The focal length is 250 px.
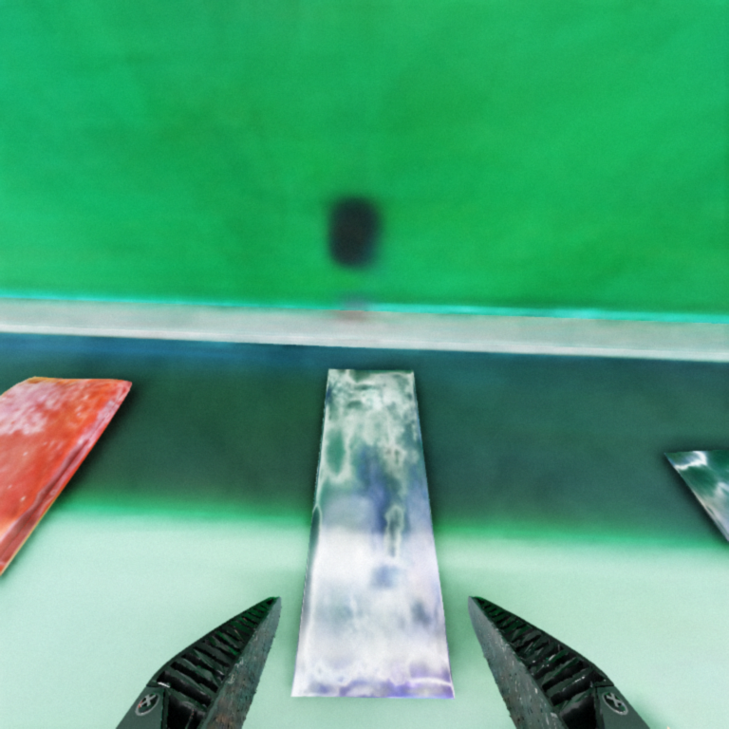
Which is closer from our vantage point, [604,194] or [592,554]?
[592,554]

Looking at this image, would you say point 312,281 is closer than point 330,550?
No

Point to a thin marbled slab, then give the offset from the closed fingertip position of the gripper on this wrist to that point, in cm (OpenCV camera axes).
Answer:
(379, 652), offset (0.2, 2.5, -1.7)

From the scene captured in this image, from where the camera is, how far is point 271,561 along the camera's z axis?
157 mm

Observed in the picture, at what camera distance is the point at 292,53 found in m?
0.14

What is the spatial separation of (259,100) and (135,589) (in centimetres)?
30.9

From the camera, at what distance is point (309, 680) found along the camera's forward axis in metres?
0.12

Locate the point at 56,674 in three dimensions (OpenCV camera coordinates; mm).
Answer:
(-159, 160, 130)

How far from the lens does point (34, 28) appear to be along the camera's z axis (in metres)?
0.14

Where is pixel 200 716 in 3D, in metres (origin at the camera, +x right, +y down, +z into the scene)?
(-0.049, 0.104, 0.075)

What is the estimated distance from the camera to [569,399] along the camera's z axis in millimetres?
225

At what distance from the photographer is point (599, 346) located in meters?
0.24

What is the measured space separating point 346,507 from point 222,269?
0.25 metres

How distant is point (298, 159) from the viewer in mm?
184

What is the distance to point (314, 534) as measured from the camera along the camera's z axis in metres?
0.16

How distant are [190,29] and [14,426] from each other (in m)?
0.29

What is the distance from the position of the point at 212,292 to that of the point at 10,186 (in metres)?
0.16

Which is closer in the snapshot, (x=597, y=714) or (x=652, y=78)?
(x=597, y=714)
